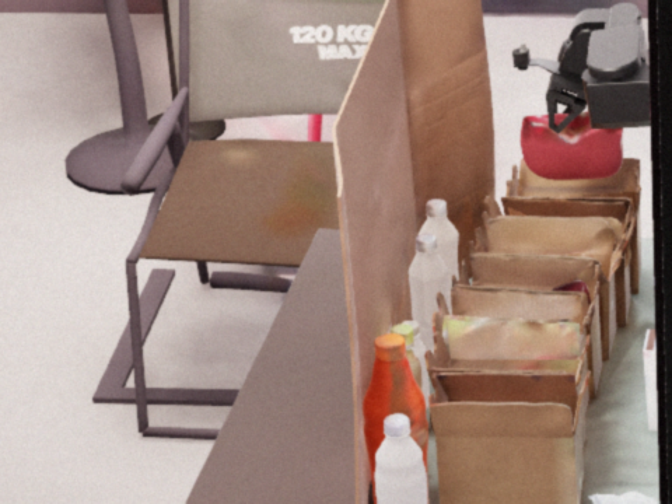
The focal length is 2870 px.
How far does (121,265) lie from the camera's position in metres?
6.215

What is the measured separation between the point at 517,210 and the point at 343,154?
71.1 centimetres

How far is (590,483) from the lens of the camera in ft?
14.191

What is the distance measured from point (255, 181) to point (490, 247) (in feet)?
3.267

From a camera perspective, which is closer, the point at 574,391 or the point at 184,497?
the point at 574,391

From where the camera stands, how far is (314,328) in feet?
15.827

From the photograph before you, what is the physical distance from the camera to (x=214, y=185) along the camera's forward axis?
5.628 meters

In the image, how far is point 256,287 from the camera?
19.888 feet

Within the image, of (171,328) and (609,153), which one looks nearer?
(609,153)

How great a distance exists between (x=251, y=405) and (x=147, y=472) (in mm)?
874

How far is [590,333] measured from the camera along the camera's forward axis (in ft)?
14.740

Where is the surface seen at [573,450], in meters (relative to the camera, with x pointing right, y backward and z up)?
(0.347, -4.198, -0.290)

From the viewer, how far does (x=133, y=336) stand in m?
5.511

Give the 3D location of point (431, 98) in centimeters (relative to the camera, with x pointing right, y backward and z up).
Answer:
(15.7, -471.4, 25.2)

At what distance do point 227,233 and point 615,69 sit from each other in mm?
1345

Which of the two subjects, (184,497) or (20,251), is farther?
(20,251)

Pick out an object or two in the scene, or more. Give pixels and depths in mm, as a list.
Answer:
- cardboard box (486, 441): 4209 mm

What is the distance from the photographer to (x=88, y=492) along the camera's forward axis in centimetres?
538.9
